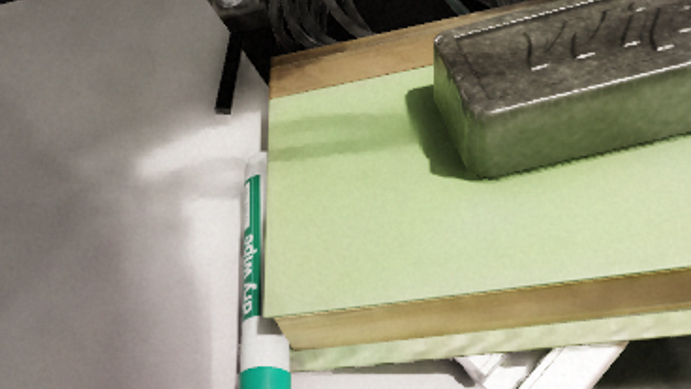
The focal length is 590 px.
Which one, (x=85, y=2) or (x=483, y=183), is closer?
(x=483, y=183)

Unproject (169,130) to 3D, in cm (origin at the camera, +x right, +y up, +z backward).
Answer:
(-8.2, 3.0, -26.2)

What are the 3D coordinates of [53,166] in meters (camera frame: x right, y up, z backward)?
(-0.129, 0.012, -0.241)

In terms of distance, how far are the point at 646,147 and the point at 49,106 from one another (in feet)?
0.80

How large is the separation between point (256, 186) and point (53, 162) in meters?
0.09

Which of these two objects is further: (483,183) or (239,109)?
(239,109)

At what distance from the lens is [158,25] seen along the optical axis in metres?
0.30

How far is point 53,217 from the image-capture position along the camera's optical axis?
22.6 centimetres

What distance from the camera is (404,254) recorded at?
18.7cm

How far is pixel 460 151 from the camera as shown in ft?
0.67

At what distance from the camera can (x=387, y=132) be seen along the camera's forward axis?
0.23 m

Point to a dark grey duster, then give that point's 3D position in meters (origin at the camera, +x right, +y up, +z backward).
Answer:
[526,111], at (0.051, 0.024, -0.182)

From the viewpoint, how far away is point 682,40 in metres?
0.19

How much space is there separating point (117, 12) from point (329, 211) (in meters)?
0.19

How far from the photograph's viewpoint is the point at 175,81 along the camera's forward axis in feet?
0.92

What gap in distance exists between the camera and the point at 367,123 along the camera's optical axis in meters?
0.23

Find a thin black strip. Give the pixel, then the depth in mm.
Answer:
(222,100), 270 mm

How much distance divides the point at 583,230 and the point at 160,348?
0.462ft
